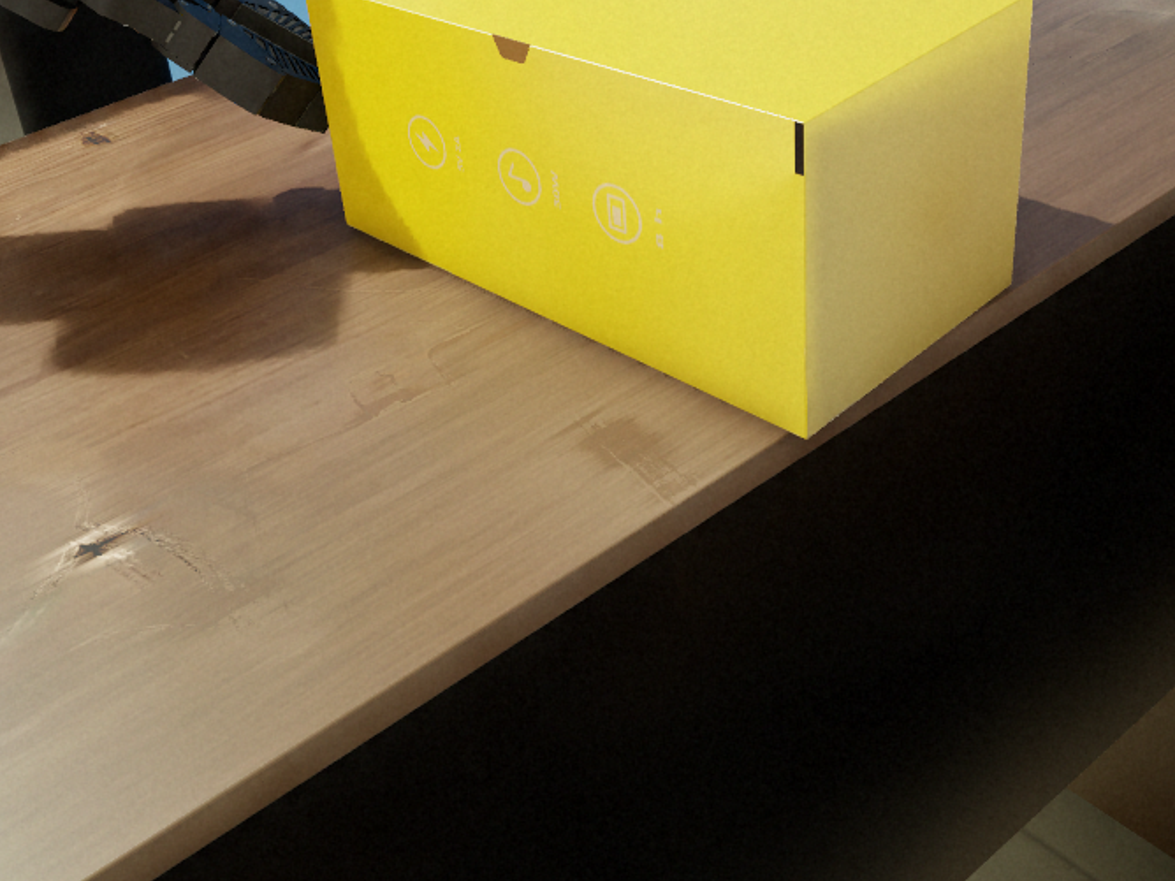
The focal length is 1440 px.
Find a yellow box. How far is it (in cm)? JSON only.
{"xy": [561, 88], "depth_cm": 53.1}
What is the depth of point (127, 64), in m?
1.30
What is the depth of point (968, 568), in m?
0.68
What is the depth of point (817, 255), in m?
0.47
